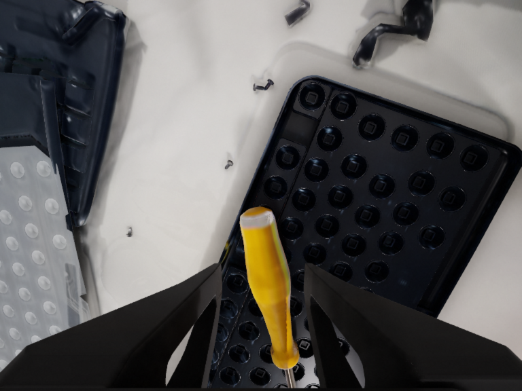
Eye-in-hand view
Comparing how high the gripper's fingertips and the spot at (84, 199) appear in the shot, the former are lower.
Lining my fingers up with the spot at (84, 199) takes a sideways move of 5 inches left.
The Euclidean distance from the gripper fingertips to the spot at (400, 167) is 4 inches.
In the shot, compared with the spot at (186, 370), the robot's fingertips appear higher.
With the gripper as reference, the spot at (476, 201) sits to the right.
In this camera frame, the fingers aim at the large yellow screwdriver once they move down.
